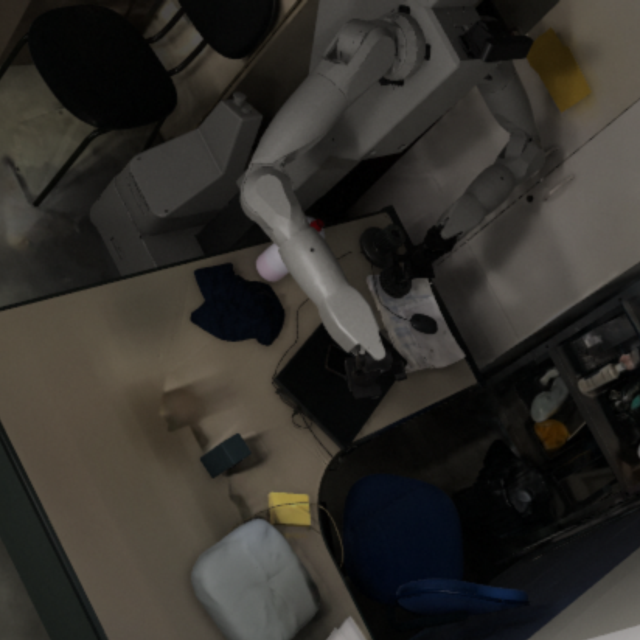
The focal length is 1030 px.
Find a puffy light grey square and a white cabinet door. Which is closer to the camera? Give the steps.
Puffy light grey square: pixel (241, 567), depth ≈ 223.9 cm
White cabinet door: pixel (605, 226), depth ≈ 322.5 cm
Comparison: 223.9 < 322.5
Answer: puffy light grey square
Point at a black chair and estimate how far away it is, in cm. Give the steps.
Position in the image: (62, 50)
Edges: (86, 4), (164, 119)
Apparent span = √((164 − 86)² + (119 − 4)²) = 139 px
Real span ≈ 41.5 cm
Depth = focal length × real span ÷ apparent span = 1030 × 41.5 ÷ 139 = 307.5 cm
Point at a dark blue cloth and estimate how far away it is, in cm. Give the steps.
Position in the image: (260, 306)
Edges: (205, 299), (282, 308)
Apparent span = √((282 − 205)² + (308 − 299)²) = 78 px
Real span ≈ 19.9 cm
Depth = focal length × real span ÷ apparent span = 1030 × 19.9 ÷ 78 = 262.8 cm
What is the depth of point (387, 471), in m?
3.684
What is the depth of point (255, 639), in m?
2.199
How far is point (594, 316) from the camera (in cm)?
339.9
